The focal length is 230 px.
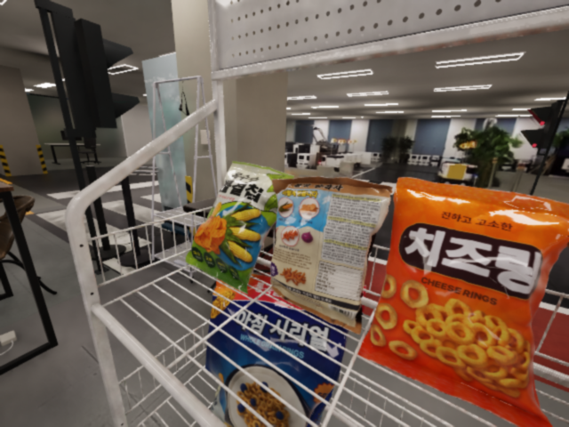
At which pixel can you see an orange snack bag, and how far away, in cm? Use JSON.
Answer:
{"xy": [456, 248], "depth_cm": 23.7}

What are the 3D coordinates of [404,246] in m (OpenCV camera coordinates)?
(0.140, 0.039, 0.270)

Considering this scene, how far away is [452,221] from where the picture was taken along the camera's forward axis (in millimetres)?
252

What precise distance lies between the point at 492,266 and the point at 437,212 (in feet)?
0.236

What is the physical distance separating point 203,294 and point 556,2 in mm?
1965

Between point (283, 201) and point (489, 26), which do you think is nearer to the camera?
point (489, 26)

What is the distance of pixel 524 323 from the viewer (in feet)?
0.683

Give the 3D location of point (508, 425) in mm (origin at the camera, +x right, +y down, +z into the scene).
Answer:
(976, 922, 1011)

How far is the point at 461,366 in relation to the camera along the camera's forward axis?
0.223 metres

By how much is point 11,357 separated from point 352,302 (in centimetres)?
190.5

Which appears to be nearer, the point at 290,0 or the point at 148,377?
the point at 290,0

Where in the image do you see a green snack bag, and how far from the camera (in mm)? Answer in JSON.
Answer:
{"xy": [236, 200], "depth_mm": 397}

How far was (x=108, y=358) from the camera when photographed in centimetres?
36.7

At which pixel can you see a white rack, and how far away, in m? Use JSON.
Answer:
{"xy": [299, 57], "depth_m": 0.328}

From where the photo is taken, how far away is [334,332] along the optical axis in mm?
352

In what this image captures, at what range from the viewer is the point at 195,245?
0.427 meters

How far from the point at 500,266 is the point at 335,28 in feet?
1.094

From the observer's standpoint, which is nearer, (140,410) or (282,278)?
(282,278)

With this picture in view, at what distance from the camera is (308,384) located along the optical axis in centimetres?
33.0

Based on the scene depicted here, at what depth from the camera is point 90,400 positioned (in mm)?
1042
